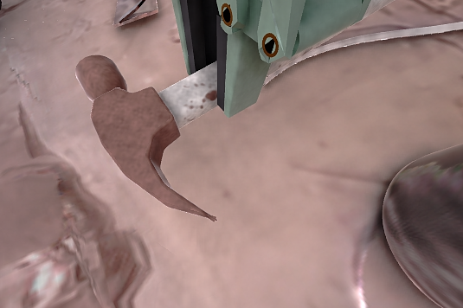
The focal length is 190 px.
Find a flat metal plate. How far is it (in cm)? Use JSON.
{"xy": [138, 6], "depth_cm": 21.3}
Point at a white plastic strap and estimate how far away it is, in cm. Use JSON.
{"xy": [460, 24], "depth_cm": 19.3}
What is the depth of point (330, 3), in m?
0.05
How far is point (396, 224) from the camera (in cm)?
12.9
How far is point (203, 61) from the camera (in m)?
0.12
